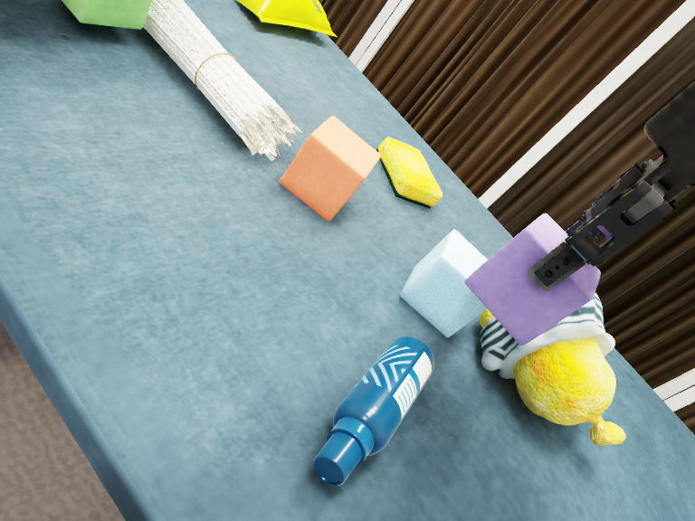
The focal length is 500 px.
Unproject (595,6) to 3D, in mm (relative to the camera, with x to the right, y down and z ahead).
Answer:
(474, -486, 967)

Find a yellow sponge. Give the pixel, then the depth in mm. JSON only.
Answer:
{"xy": [408, 178], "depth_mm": 667}

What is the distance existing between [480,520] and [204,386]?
0.808 feet

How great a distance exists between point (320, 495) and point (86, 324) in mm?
188

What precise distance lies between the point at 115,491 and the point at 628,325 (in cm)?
89.5

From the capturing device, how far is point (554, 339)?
0.50 meters

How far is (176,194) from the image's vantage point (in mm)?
438

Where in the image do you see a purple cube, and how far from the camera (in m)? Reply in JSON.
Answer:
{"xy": [518, 305], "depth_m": 0.401}

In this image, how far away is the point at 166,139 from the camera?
47.8 cm

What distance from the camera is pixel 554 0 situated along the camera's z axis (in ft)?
3.31

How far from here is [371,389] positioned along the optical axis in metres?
0.37

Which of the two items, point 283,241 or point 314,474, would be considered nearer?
point 314,474

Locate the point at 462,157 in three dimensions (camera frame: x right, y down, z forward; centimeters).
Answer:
(27.1, -24.1, 118.6)

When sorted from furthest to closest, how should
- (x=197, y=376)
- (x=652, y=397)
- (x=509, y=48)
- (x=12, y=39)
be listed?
(x=509, y=48)
(x=652, y=397)
(x=12, y=39)
(x=197, y=376)

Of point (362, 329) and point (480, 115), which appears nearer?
point (362, 329)

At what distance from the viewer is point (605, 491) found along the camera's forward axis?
53.2 centimetres

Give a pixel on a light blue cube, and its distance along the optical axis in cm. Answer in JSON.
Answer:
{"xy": [448, 307], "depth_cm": 52.0}

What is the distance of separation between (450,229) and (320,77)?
0.32m

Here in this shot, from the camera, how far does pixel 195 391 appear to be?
1.090ft

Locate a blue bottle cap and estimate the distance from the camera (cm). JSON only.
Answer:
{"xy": [343, 450], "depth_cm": 32.8}

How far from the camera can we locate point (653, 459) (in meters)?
0.64

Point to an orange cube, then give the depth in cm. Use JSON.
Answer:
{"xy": [330, 163], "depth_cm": 51.0}
